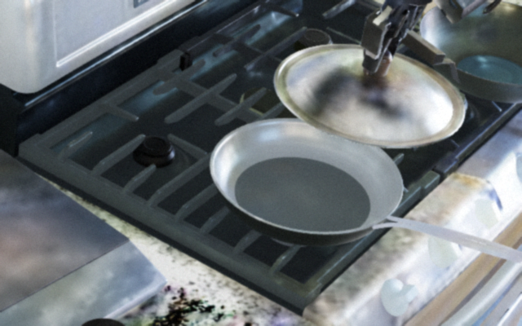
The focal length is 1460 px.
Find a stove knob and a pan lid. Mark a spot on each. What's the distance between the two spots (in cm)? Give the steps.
Stove knob: pixel (400, 292), depth ≈ 192.4 cm
Pan lid: pixel (418, 97), depth ≈ 198.6 cm
Offset in the image plane ≈ 26.1 cm
Depth offset = 198.6 − 192.4 = 6.2 cm
Distance = √(offset in the image plane² + depth offset²) = √(26.1² + 6.2²) = 26.8 cm
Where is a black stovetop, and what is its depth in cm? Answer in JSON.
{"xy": [214, 33], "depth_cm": 237.4}
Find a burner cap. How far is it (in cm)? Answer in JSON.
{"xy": [147, 147], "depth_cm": 212.0}
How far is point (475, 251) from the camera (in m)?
2.077
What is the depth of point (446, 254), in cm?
201.3
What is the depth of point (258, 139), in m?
2.087
